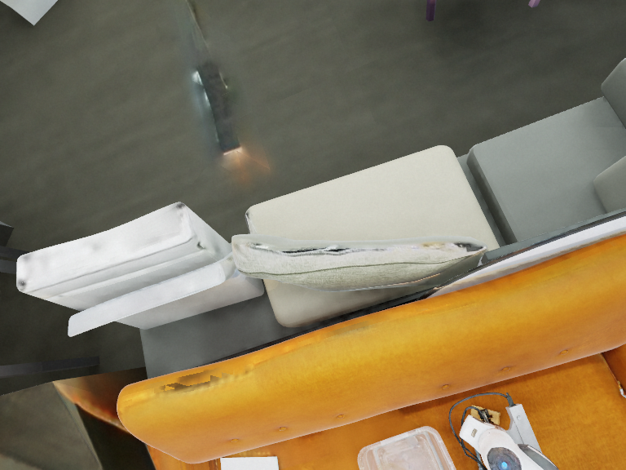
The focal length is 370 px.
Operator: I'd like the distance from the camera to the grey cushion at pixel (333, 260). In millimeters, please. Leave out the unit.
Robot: 980
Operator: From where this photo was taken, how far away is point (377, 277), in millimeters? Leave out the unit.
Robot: 1041
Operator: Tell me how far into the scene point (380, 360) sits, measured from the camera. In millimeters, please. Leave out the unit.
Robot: 1017
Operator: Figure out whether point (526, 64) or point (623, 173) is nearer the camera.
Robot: point (623, 173)
